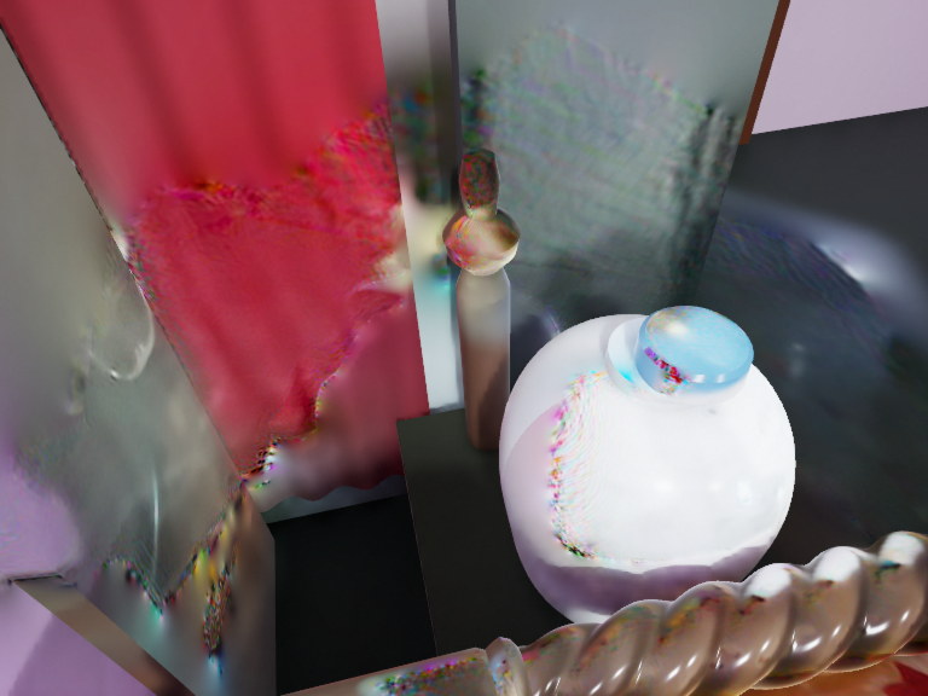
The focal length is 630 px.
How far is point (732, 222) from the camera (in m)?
1.67
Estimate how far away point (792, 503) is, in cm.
108.9
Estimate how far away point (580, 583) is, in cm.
56.4
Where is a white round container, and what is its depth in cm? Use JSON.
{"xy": [587, 428], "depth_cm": 51.8}
